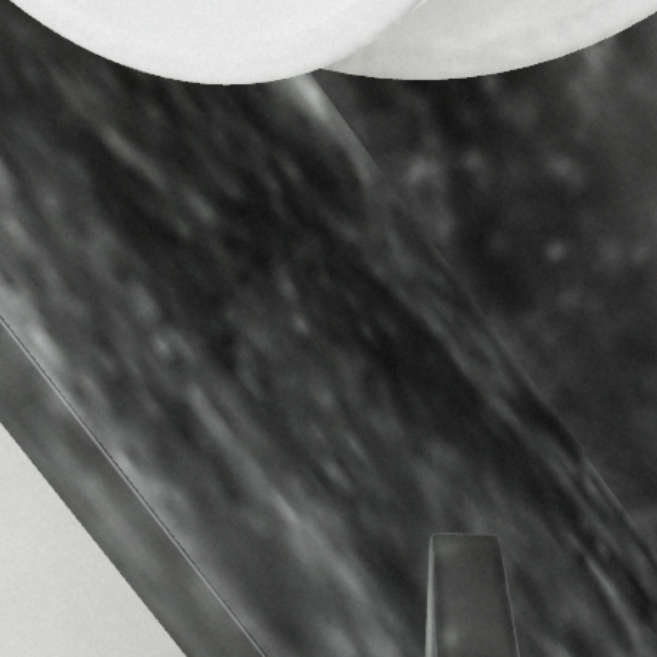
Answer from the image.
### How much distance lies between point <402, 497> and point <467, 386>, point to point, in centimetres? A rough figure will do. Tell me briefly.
Around 3 centimetres, point to point.

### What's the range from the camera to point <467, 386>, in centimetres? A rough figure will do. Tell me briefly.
Roughly 29 centimetres from the viewpoint.

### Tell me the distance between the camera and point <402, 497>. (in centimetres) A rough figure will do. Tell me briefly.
Looks like 26 centimetres.

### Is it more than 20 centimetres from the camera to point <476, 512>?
Yes.

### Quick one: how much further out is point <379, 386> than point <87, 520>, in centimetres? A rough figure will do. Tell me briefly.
Around 4 centimetres deeper.

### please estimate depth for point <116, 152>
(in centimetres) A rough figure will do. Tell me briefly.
Maybe 25 centimetres.

